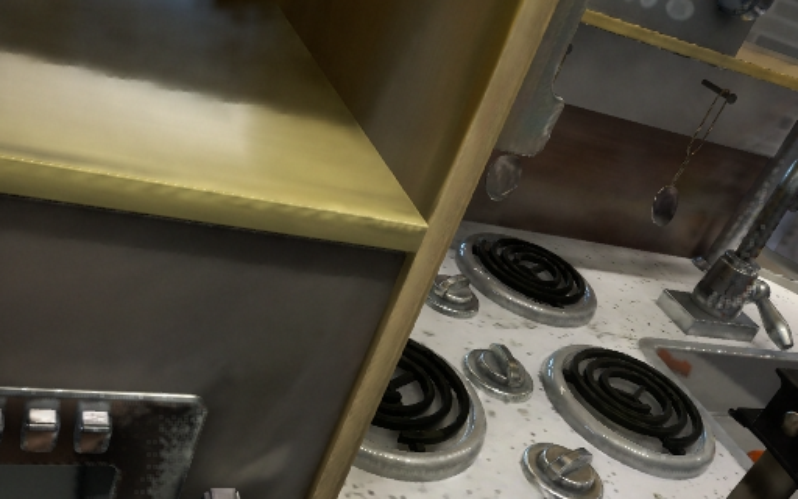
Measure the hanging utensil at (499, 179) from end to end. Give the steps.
True span ≈ 4.1 cm
Endpoints: (487, 193), (519, 160)
Span in pixels = √((519 - 487)² + (193 - 160)²) = 46 px
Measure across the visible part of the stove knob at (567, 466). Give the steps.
True span ≈ 2.4 cm
Endpoints: (567, 449), (567, 489)
Span in pixels = 489 - 449 = 40 px
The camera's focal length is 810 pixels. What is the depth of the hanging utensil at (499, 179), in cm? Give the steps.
Distance from the camera = focal length × true span / span in pixels = 810 × 4.1 / 46 = 72.2 cm
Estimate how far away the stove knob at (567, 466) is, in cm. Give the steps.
Distance from the camera = focal length × true span / span in pixels = 810 × 2.4 / 40 = 48.6 cm
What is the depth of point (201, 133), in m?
0.30
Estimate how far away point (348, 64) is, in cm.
38.8
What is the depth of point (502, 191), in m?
0.73
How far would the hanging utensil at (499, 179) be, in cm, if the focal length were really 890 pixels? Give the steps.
Distance from the camera = focal length × true span / span in pixels = 890 × 4.1 / 46 = 79.3 cm
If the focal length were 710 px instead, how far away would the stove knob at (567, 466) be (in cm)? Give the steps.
Distance from the camera = focal length × true span / span in pixels = 710 × 2.4 / 40 = 42.6 cm
